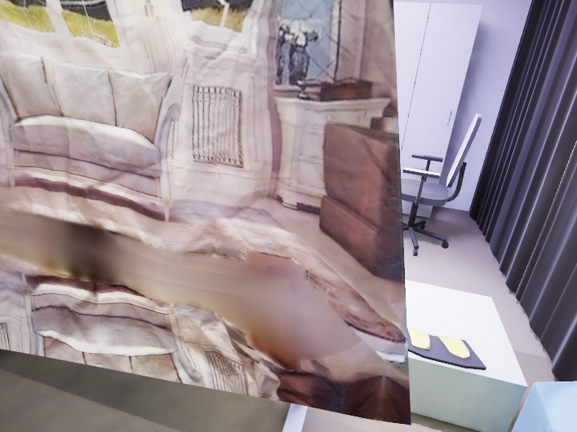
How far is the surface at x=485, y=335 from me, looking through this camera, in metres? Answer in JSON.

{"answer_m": 1.67}

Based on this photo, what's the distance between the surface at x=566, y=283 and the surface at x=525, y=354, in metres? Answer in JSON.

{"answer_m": 0.45}

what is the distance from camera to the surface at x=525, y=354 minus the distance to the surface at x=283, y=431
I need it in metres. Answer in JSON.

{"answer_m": 0.56}

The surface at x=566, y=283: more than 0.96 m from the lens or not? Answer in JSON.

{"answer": true}

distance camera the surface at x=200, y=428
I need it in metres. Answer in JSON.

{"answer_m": 1.47}

